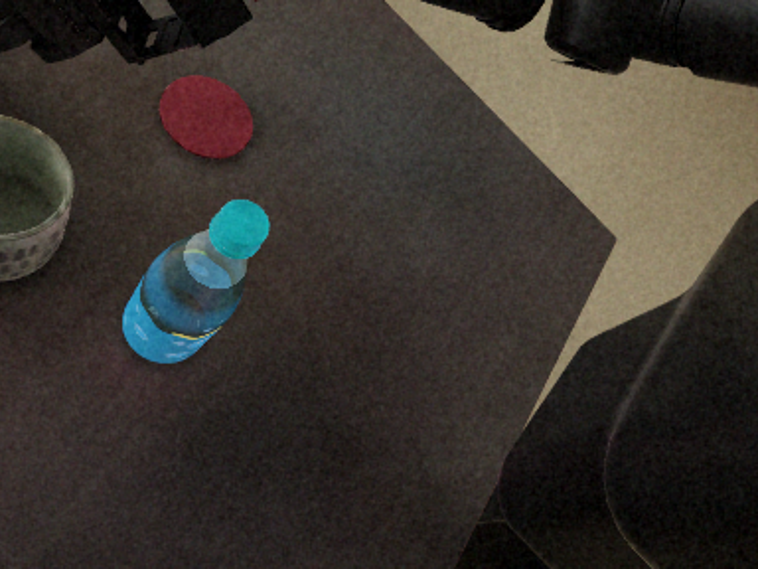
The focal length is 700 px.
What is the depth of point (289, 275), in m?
0.676
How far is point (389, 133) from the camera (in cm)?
79.9
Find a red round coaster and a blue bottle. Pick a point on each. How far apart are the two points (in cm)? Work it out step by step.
Red round coaster: at (218, 129), depth ≈ 68.3 cm
Blue bottle: at (198, 279), depth ≈ 45.2 cm
Offset across the image ≈ 15.7 cm
Depth offset = 68.3 − 45.2 = 23.1 cm
Total distance = √(offset across the image² + depth offset²) = √(15.7² + 23.1²) = 27.9 cm
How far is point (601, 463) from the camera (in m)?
0.366
